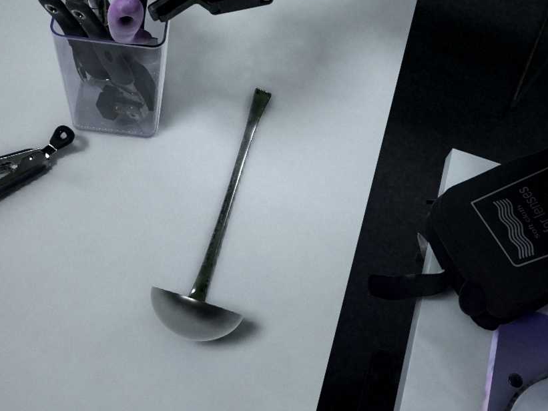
1. How far away from the viewer does the silver metal ladle @ 171,311 sit? (Unit: centimetres) Roughly is fine.
64 cm.
2. how far away is the black case @ 537,255 from the camera in this shot
(Unit: centimetres) Roughly is fine.
71 cm.
3. So how far away from us is the dark handled utensil @ 66,15 in this picture? (Unit: centimetres) Roughly is fine.
64 cm.
4. Relative to the camera, is pixel 125,14 nearer than pixel 533,203? Answer yes or no.
Yes.
